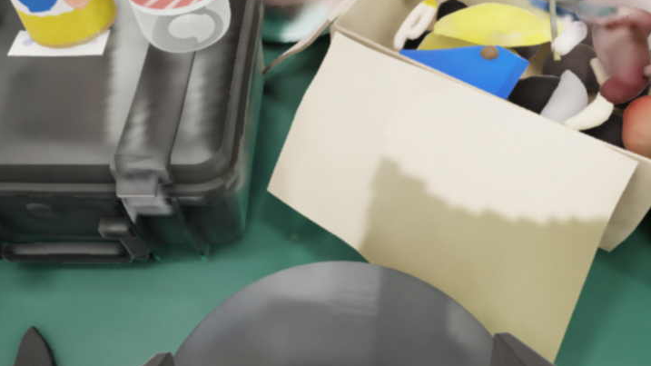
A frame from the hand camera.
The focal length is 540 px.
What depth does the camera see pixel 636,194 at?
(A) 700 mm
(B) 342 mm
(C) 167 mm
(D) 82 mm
B
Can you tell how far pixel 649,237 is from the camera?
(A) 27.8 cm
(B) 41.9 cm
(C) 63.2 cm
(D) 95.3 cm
B
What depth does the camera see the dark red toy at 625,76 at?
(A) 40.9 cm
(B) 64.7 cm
A
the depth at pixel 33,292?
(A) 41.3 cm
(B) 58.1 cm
A
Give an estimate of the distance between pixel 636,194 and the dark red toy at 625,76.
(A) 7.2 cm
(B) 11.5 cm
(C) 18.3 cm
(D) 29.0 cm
B
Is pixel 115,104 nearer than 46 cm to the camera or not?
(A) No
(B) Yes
B
